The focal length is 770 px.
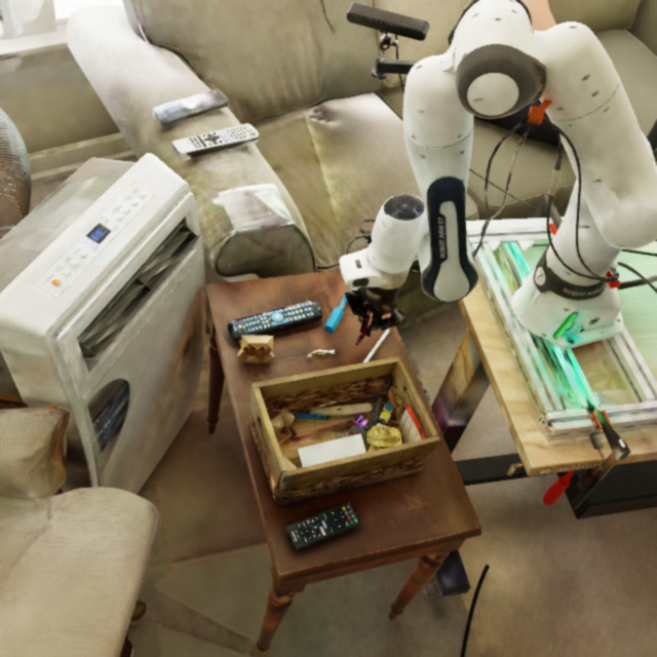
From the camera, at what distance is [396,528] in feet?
4.581

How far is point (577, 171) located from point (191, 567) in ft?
4.239

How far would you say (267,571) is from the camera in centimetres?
189.4

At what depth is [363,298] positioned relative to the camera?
1.539m

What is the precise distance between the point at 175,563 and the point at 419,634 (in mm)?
619

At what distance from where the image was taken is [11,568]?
1365 mm

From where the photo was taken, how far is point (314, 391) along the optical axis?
1464 mm

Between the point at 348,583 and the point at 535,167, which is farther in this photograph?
the point at 535,167

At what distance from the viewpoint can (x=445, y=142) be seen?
117.0cm

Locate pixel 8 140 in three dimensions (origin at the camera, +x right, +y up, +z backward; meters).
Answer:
(-0.748, 0.441, -1.792)

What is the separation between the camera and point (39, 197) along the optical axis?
8.395 feet

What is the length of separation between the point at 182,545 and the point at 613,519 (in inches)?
46.45

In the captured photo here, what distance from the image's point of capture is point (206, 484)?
6.606 ft

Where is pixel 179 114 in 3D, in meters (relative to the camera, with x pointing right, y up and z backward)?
(-0.348, 0.498, -1.783)

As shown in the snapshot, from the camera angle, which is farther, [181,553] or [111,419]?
[181,553]

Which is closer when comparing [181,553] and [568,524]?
[181,553]

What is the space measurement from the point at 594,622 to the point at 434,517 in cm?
80.8
